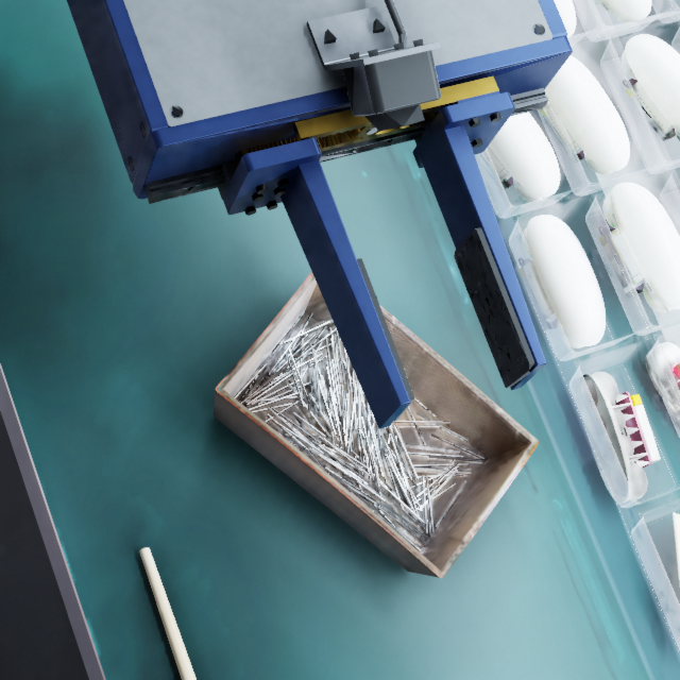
Euclidean the light wooden stick seen at (154,580)–pixel (351,169): 8.5 inches.
the finished case seen at (601,146) camera distance: 35.3 inches.
d(the finished case seen at (601,146), pixel (442,566)): 8.3 inches.
distance from camera to pixel (164,171): 25.8 inches.
depth reading for the light wooden stick seen at (154,580): 32.2 inches.
deeper object, pixel (351,169) vs pixel (6,616): Pixel (6,616).
